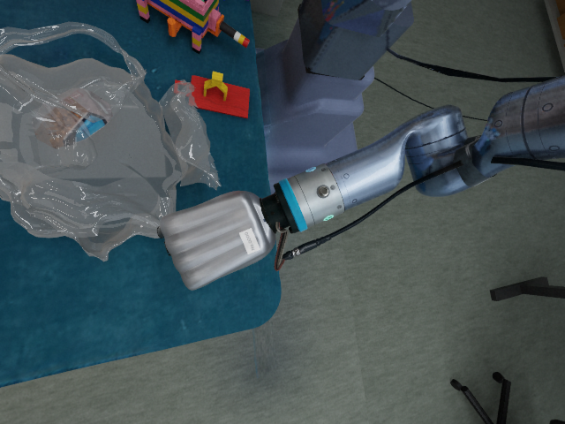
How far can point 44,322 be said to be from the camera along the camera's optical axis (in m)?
0.402

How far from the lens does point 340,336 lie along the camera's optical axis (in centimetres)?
135.0

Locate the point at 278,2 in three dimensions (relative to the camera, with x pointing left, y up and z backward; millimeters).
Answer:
(22, 1179, -1437)

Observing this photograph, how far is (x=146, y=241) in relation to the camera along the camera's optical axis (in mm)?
466

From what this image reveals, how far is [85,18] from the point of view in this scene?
1.619ft

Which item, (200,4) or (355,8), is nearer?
(355,8)

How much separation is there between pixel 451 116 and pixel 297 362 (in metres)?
1.316

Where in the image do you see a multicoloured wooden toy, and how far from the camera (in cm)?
(199, 16), 48.1 cm

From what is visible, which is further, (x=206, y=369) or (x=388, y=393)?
(x=388, y=393)

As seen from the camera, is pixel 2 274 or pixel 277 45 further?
pixel 277 45

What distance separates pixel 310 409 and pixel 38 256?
1321 millimetres

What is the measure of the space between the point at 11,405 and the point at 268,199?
4.403 ft

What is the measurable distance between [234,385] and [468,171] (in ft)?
4.225

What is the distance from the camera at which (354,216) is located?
4.917 feet

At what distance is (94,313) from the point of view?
424 millimetres

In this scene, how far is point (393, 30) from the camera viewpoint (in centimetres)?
52.6

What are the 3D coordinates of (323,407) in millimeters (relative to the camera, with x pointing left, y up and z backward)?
(-203, -965, -1261)

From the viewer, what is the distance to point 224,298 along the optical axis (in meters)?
0.494

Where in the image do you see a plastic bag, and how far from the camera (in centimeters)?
(88, 188), 30.1 centimeters

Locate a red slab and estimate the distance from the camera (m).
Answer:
(218, 102), 0.549 m
